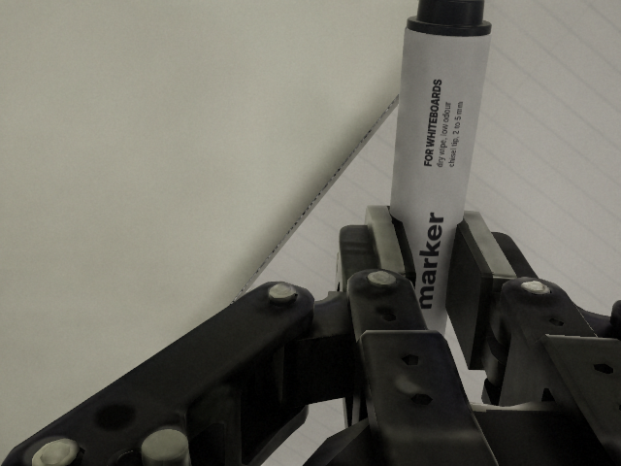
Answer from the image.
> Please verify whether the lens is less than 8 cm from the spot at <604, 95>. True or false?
false
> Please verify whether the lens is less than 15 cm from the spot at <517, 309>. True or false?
true
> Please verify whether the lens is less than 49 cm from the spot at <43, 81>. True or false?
true
